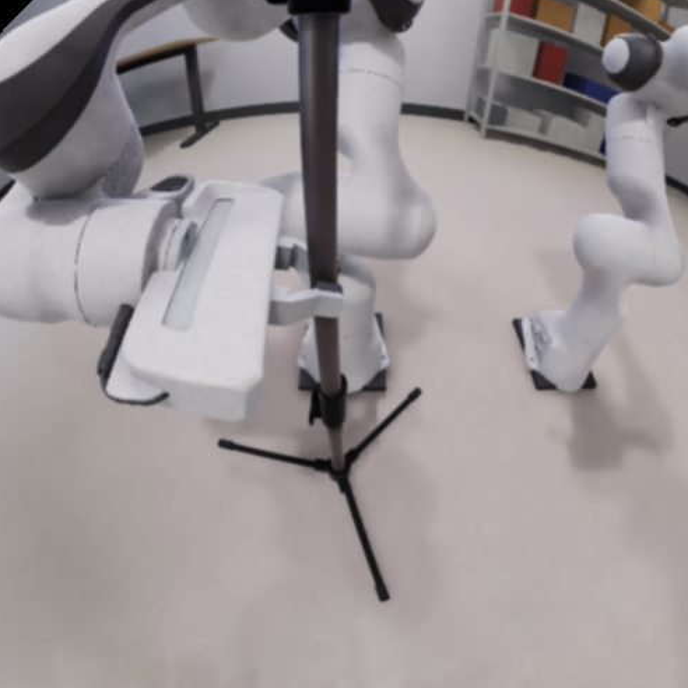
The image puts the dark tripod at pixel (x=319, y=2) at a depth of 94 millimetres.
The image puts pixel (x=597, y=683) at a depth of 255 millimetres.
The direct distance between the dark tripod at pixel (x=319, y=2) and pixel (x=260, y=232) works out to 152 millimetres.
